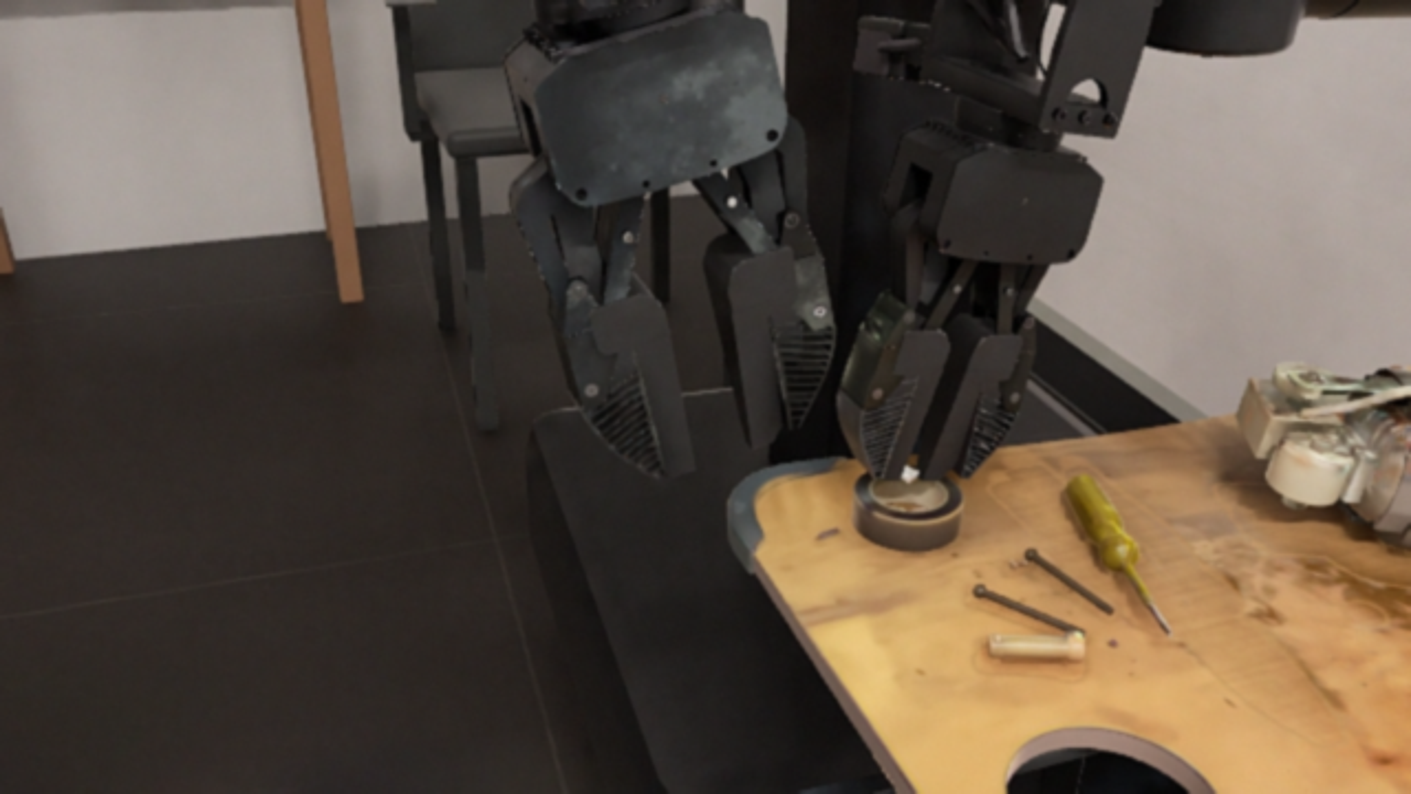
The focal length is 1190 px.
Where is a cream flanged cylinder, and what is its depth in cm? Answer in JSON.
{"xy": [1063, 645], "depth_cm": 51.5}
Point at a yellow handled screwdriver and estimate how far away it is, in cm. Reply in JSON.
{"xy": [1096, 526], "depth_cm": 59.1}
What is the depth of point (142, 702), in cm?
122.5
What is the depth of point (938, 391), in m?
0.593
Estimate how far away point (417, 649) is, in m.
1.305
